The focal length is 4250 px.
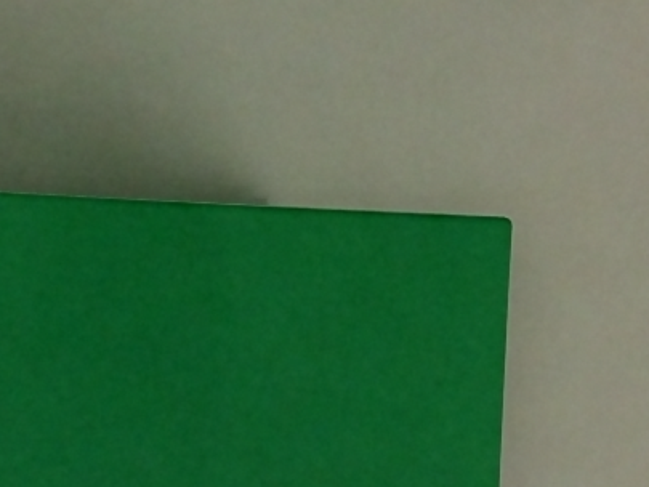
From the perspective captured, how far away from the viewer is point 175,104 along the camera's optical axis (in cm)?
41.2

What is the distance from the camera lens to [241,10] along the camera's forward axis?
41.5 centimetres

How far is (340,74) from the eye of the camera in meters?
0.42

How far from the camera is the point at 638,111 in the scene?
1.424 feet

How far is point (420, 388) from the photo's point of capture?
0.37 meters

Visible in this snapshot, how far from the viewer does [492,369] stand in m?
0.37

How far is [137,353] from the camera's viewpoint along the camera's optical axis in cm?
35.7

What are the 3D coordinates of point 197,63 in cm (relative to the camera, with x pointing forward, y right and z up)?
(41.3, -1.2, 1.8)

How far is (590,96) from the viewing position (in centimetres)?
43.2

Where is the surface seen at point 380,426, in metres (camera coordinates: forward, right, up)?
(0.366, 0.005, -0.016)

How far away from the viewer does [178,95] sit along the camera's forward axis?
412 mm

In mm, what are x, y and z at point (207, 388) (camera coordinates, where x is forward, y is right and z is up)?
(359, -10, -12)
